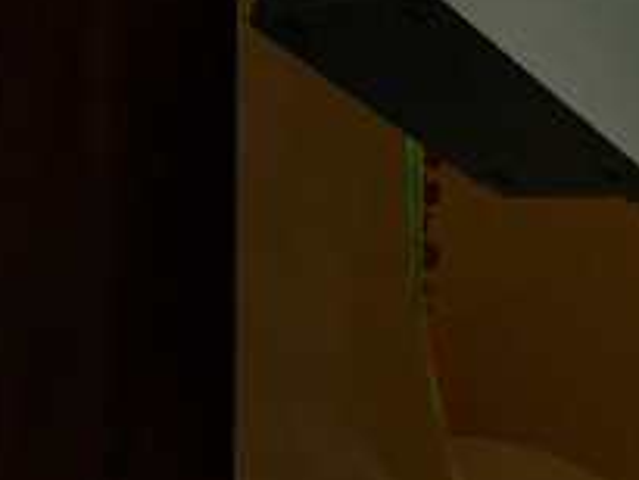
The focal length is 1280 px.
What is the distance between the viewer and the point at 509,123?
0.216 m

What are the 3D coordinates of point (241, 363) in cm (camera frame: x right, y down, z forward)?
(-2.6, 4.3, 46.6)

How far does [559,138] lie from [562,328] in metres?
0.347

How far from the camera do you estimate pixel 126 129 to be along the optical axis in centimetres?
39.7

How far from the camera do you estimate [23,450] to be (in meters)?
0.375

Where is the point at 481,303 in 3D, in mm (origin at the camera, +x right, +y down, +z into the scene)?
(74, 29, 582)

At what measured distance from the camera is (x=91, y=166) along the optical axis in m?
0.391

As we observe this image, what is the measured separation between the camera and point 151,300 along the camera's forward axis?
1.294ft

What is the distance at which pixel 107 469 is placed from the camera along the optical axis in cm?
38.4

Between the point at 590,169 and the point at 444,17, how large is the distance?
5.3 centimetres

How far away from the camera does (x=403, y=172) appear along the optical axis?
0.355 meters

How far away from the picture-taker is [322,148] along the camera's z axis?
400mm

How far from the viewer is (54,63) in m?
0.390

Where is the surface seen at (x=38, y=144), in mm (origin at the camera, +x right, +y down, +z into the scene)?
(-79, -28, 386)
